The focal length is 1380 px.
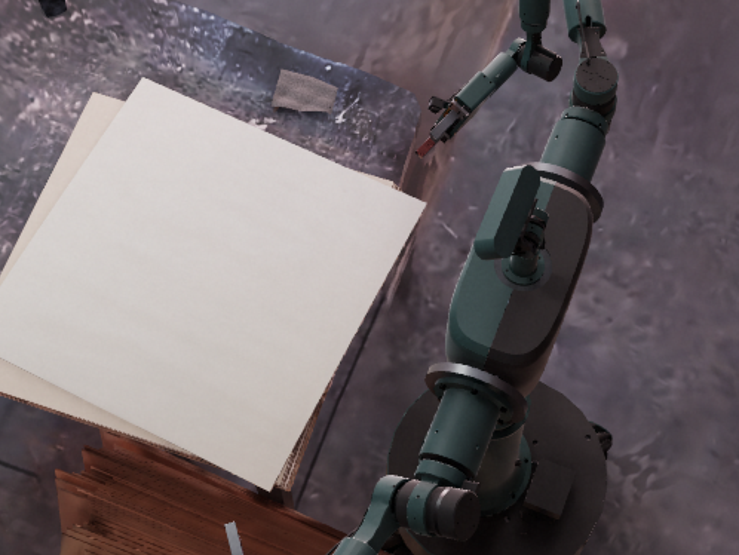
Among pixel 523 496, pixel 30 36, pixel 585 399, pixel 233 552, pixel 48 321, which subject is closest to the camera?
pixel 233 552

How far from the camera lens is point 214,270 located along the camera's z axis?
253.4 centimetres

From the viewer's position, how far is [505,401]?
211.7 cm

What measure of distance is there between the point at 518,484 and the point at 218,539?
2.362 feet

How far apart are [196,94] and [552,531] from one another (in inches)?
47.64

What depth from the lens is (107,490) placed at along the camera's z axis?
2716 mm

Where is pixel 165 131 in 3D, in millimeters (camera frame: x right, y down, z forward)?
(-390, -280, 2655)

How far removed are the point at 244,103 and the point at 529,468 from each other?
40.29 inches

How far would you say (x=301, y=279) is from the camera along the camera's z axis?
2526 millimetres

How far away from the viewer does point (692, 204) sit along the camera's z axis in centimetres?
365.1

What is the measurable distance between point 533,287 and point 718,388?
1.457 metres

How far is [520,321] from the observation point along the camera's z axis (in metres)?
2.110

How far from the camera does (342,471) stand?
334.6cm

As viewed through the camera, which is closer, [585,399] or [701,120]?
[585,399]

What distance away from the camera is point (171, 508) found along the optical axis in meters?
2.698

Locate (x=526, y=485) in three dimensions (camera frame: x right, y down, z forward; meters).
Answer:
(0.345, 0.459, 3.053)

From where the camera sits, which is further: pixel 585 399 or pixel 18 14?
pixel 585 399
